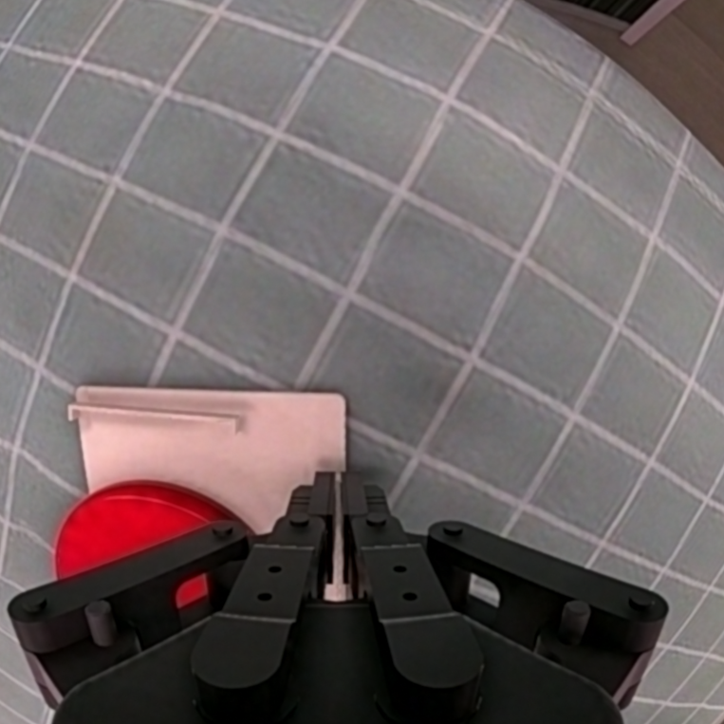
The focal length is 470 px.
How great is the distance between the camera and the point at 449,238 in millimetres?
153

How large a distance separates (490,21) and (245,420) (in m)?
0.18

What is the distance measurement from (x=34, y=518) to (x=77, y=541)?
0.123 feet

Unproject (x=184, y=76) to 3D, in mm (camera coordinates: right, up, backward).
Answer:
(-64, 106, -140)

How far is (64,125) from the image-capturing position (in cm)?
13.9

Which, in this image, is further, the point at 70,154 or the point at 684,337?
the point at 684,337

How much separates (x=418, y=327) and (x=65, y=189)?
0.14 m

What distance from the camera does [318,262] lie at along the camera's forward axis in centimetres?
15.2

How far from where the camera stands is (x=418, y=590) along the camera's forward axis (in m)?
0.07

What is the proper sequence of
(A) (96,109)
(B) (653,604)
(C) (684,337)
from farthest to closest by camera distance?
(C) (684,337) → (A) (96,109) → (B) (653,604)

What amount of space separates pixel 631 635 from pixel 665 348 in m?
0.14

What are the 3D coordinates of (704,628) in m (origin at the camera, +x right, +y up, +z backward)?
(0.199, -0.149, -0.184)

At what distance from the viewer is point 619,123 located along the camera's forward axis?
5.92 inches

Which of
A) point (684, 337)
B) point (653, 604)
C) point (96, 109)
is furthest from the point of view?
point (684, 337)

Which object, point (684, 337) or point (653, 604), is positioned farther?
point (684, 337)

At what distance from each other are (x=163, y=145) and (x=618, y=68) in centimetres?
18.4

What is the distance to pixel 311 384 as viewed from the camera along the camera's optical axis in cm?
15.6

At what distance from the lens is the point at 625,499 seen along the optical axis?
169 mm

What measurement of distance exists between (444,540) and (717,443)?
16.2cm

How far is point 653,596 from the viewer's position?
0.226 feet

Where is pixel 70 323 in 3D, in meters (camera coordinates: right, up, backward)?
(-0.108, 0.015, -0.149)

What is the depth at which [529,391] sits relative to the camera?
161mm

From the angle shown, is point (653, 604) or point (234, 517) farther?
point (234, 517)
